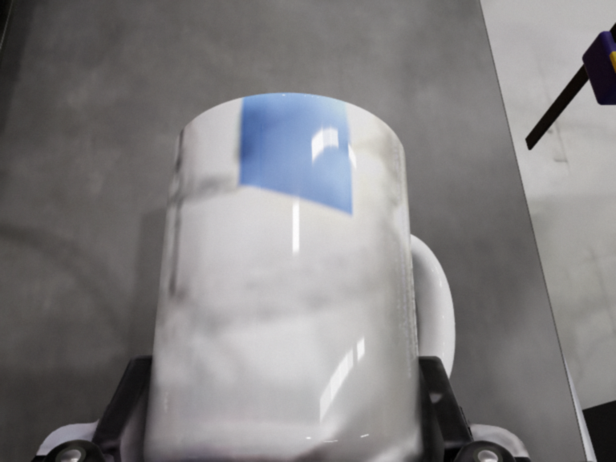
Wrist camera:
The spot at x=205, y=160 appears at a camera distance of 16.4 cm.
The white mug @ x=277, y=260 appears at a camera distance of 14.4 cm.
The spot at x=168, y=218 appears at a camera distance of 17.2 cm.
